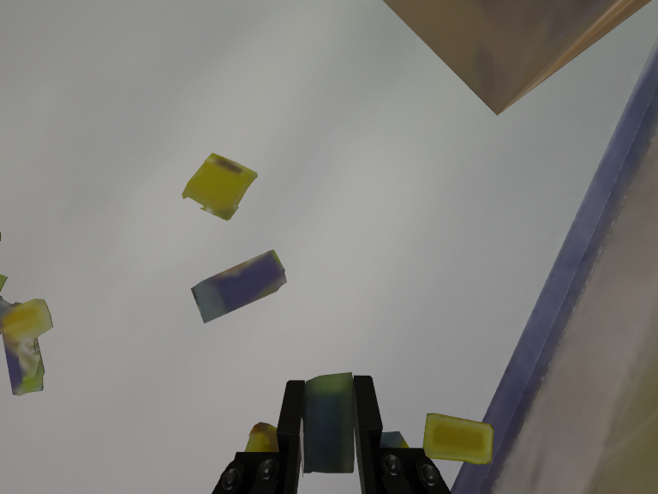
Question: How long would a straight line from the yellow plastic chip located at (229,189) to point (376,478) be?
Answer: 15.8 centimeters

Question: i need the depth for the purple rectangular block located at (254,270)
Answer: 14.6 centimeters

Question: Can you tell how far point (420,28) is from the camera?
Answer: 17.2 centimeters

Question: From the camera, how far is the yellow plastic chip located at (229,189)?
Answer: 15.5 centimeters

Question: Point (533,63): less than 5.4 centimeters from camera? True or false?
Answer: false

